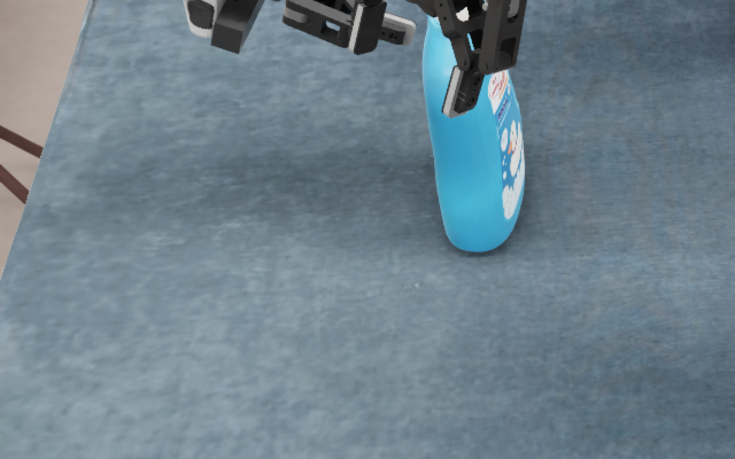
(1) Is the spot at (501, 59) in front of the spot at (507, 124), as seen from the camera? (yes/no)
Solution: Yes.
(2) Tell me which of the spot at (546, 450) and the spot at (645, 59) is more distant from the lens.
Solution: The spot at (645, 59).
(3) Find the distance between the spot at (493, 413) and the camera.
Solution: About 1.35 meters.
(4) In this image, is the spot at (663, 388) over 0.59 meters away from the camera? (yes/no)
Solution: Yes.
(5) What's the z-distance of the spot at (458, 160) from the camera?
Solution: About 1.42 meters.
(6) how far between the spot at (645, 59) and the spot at (501, 59)
Solution: About 0.64 meters.
